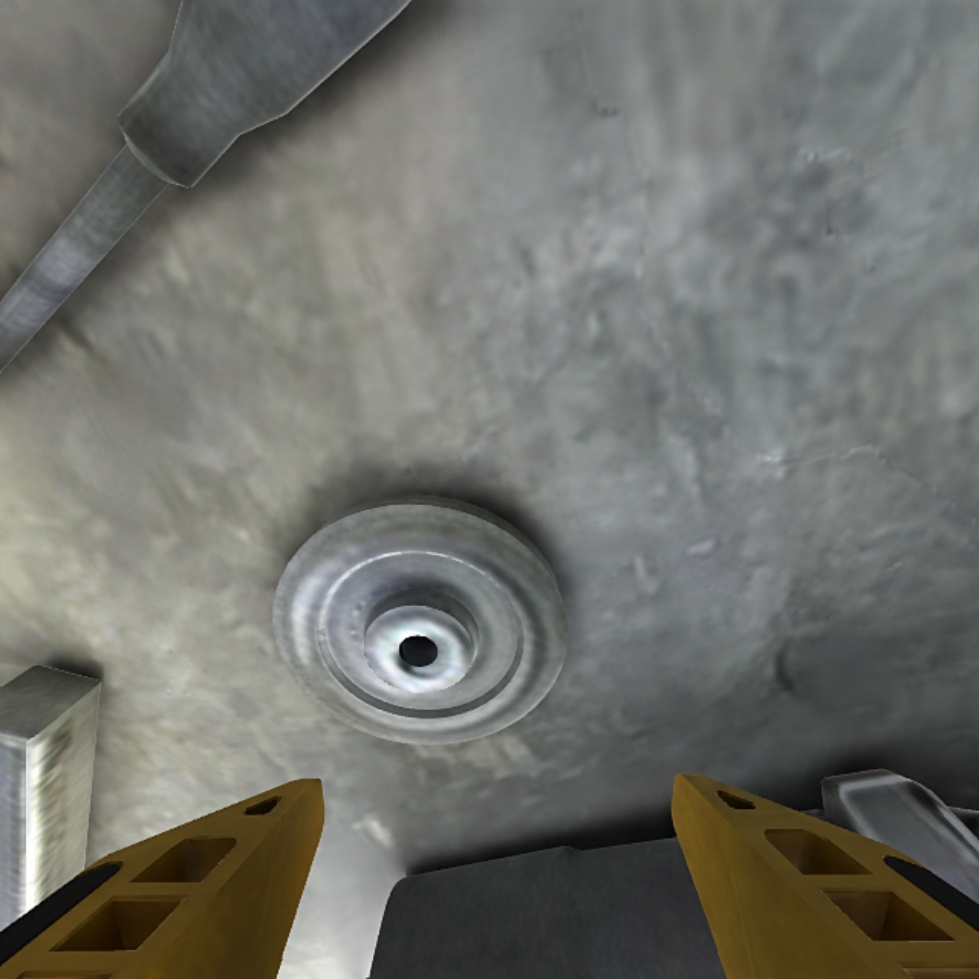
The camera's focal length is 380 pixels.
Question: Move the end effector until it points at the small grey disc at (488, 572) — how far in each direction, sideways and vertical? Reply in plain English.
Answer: Needs 3 millimetres left and 44 millimetres up to point at the small grey disc at (488, 572).

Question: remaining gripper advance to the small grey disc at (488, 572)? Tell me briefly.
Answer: About 33 millimetres along the axis.

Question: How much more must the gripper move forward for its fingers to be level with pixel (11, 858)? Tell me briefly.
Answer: 36 millimetres or so.

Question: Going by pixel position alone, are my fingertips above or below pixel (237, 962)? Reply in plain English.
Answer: The fingertips appear above pixel (237, 962) in the image.

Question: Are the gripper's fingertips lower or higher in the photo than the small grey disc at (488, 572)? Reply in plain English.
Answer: The gripper's fingertips are lower in the photo.

